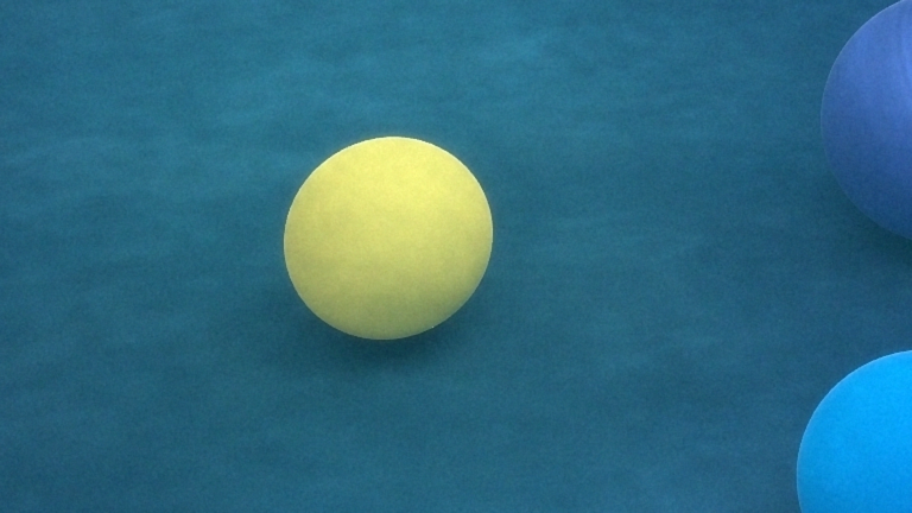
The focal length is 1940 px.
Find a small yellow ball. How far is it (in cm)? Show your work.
Location: (377, 228)
Endpoints: (313, 312), (462, 163)
Size in the image = sqrt((462 - 313)^2 + (312 - 163)^2) = 211 px
Real size: about 5.0 cm
Depth = focal length * real size / size in the image = 1940 * 5.0 / 211 = 46.0 cm
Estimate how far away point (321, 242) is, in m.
0.45
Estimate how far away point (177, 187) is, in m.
0.54
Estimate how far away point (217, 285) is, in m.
0.50
